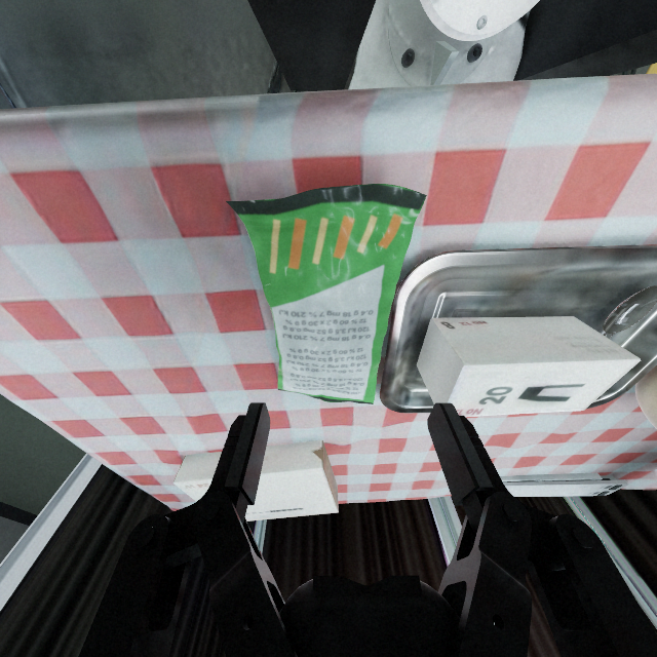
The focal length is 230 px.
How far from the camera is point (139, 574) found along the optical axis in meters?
0.066

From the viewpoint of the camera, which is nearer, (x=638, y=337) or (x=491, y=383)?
(x=491, y=383)

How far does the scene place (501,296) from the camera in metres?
0.184

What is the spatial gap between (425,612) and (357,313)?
0.121 m

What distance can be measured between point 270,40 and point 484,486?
1.873 ft

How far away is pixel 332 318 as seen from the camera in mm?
146

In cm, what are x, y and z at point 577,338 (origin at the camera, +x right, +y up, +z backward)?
(18.7, -0.7, -17.3)

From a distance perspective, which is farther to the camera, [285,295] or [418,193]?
[285,295]

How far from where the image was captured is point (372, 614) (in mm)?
61

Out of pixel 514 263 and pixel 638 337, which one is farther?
pixel 638 337

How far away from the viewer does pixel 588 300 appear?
7.41 inches

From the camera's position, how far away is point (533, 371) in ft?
0.514

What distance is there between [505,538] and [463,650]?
0.032m

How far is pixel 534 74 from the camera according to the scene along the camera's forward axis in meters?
0.453

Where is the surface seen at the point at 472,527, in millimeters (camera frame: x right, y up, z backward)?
(55, -76, -88)

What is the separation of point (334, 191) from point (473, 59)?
26.54 inches

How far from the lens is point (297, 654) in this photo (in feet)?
0.185
